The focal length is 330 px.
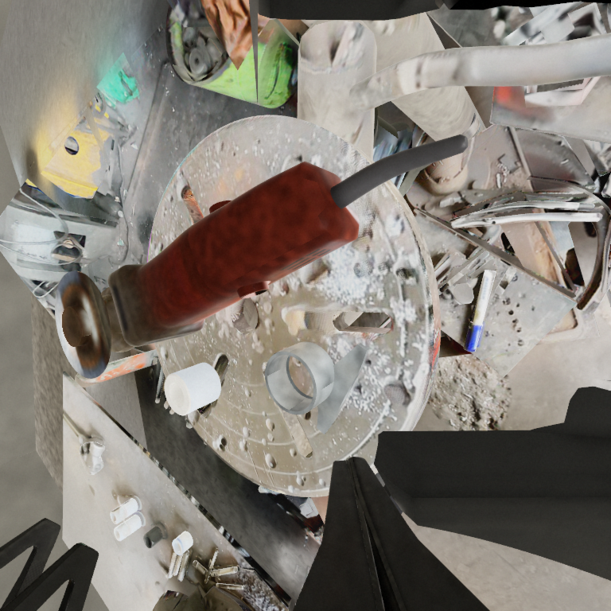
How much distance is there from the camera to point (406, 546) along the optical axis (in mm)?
61

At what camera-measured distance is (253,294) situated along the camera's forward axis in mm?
207

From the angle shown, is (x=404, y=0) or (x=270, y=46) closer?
(x=404, y=0)

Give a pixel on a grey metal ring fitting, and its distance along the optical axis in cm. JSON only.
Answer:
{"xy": [324, 375], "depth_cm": 19.4}

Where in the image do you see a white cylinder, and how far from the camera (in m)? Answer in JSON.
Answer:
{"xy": [200, 387], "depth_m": 0.263}

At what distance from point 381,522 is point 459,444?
0.065m

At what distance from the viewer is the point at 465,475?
1.6 cm

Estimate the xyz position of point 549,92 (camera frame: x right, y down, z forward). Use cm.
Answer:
(26.0, -22.7, 35.4)

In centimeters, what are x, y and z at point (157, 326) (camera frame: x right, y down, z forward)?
(-10.4, 1.5, 23.4)

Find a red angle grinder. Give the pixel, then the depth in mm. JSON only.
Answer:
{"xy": [324, 223], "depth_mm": 153}

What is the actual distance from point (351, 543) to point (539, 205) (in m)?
0.585

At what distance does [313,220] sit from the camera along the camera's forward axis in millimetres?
153

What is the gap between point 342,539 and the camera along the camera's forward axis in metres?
0.063

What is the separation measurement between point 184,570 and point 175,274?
2.702ft

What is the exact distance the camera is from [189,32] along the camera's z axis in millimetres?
851

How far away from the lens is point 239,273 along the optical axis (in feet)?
0.594

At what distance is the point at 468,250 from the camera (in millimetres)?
555

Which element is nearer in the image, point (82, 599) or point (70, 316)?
point (82, 599)

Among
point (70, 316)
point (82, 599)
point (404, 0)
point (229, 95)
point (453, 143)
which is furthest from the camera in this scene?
point (229, 95)
